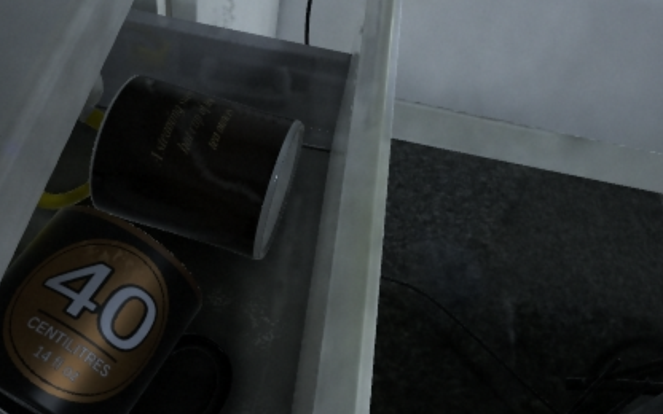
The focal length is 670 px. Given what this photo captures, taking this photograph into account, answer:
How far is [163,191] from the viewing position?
368mm

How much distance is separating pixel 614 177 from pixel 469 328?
52.6cm

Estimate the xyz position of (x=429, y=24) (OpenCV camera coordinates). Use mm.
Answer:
(177, -330, 1193)

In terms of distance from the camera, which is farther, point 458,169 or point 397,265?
point 458,169

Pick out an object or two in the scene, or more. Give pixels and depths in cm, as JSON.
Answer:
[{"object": "dark brown mug", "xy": [180, 144], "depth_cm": 36.5}]

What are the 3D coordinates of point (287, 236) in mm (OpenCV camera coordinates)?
(-29, 19, 440)

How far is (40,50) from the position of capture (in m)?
0.233

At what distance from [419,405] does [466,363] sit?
11.9cm

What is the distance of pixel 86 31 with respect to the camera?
252mm

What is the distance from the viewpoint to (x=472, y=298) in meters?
1.253

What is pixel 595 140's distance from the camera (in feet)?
4.532

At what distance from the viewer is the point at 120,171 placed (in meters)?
0.367

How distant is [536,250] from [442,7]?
524mm

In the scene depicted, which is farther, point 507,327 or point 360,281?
point 507,327

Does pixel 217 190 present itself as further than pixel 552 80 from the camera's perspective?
No

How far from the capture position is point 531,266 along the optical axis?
4.320 ft

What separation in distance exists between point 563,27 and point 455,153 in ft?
1.241

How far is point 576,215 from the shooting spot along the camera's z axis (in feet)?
4.628
